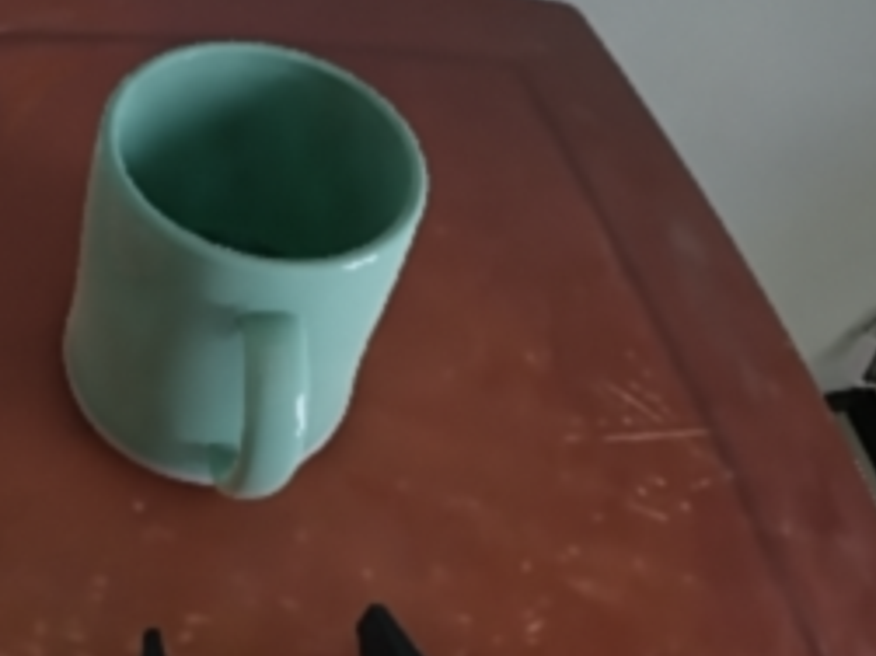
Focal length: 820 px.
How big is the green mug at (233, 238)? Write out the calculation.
Real size ≈ 12.9 cm
Endpoints: (148, 467), (303, 52)
Apparent size = √((303 − 148)² + (467 − 52)²) = 443 px
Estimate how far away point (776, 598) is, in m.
0.296
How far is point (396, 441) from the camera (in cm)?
27.9
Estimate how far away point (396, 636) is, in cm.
17.4
